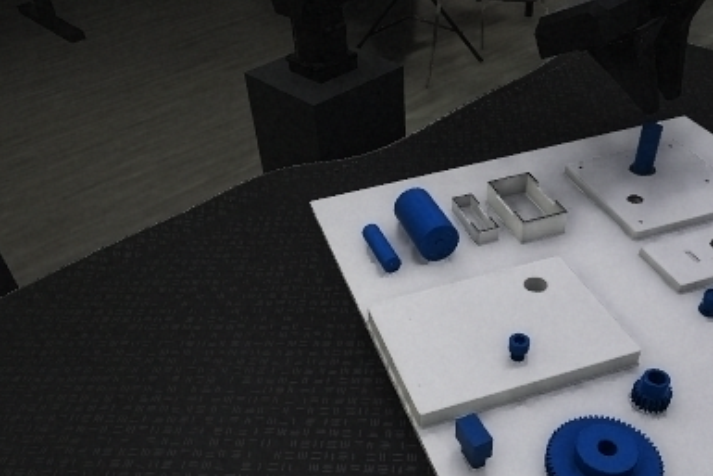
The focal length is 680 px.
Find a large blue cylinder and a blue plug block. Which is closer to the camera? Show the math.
Large blue cylinder: pixel (428, 228), depth ≈ 51.2 cm
Blue plug block: pixel (476, 450), depth ≈ 37.4 cm
Comparison: 37.4 < 51.2
Closer: blue plug block
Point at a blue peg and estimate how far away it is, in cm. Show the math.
Pixel: (649, 139)
Opposite edges: (641, 173), (653, 122)
Apparent size = √((653 - 641)² + (173 - 122)²) = 52 px
Actual size ≈ 4.3 cm
Distance = focal length · actual size / apparent size = 680 · 4.3 / 52 = 56.2 cm
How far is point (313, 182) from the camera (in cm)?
64.3
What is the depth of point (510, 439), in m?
0.404
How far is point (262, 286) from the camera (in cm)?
53.6
